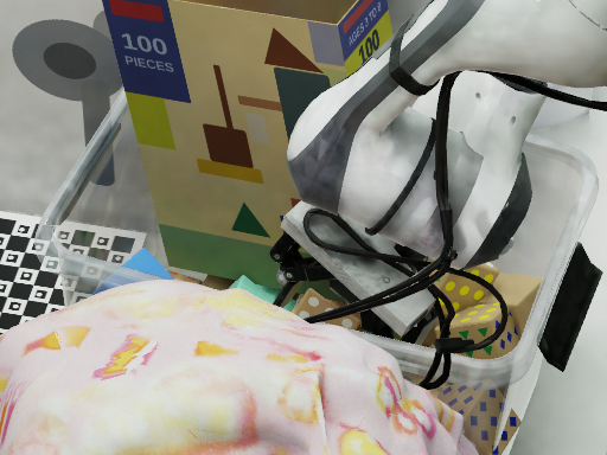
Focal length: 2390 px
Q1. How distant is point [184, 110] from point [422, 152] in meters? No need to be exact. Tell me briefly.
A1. The actual distance between point [422, 152] and point [184, 110] is close to 0.4 metres.

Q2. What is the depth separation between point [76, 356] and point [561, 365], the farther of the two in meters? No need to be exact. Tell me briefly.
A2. Compared with point [76, 356], point [561, 365] is farther from the lens by 0.3 metres.

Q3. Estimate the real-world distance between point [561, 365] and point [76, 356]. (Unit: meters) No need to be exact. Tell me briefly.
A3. The distance of point [561, 365] from point [76, 356] is about 0.5 metres.

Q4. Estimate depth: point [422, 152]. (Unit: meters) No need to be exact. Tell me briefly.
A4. Point [422, 152] has a depth from the camera of 1.8 metres.

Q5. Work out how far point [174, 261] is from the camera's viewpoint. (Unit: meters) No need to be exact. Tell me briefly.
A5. The estimated depth of point [174, 261] from the camera is 2.2 metres.

